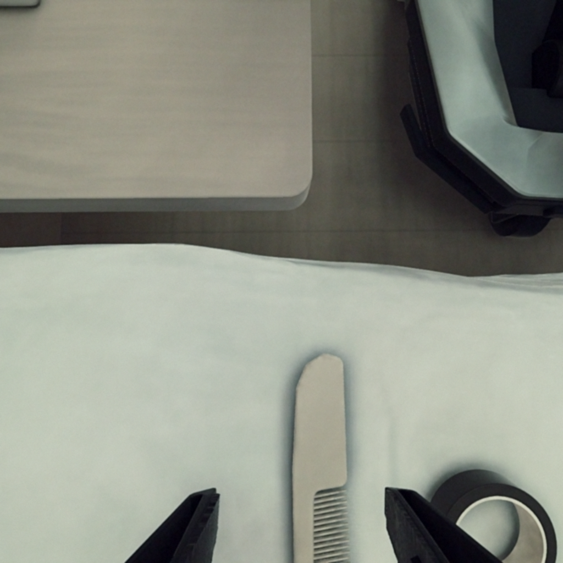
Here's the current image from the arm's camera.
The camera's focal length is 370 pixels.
| lateral correction for the point at 78,204 | 15cm to the left |
| fingertip plane to the comb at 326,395 | 5cm |
| the point at 113,88 vertical offset from gripper line, gripper frame | 22cm up |
| vertical fingertip jog to the comb in wrist frame | 2cm up |
| left or right from the fingertips to the comb | right |
